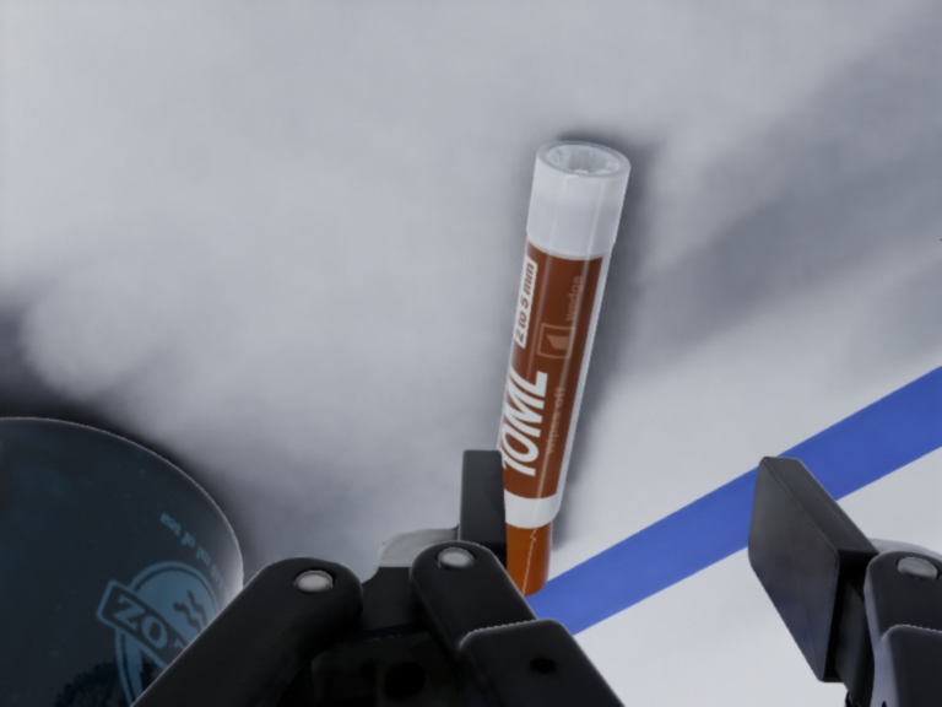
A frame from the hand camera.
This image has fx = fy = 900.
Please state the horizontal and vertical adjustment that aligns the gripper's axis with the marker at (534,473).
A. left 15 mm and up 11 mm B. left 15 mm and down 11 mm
B
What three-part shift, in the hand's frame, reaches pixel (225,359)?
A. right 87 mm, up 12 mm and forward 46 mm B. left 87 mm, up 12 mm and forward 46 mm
B
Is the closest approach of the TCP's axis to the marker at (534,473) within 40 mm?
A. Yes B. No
A
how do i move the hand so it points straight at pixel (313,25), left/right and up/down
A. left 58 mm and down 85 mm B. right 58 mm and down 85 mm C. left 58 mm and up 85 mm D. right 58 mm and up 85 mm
C
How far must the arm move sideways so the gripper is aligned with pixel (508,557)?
Left 20 mm.
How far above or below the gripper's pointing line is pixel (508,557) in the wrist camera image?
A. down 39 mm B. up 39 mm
A
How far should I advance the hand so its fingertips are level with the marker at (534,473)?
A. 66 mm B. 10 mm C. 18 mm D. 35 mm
D
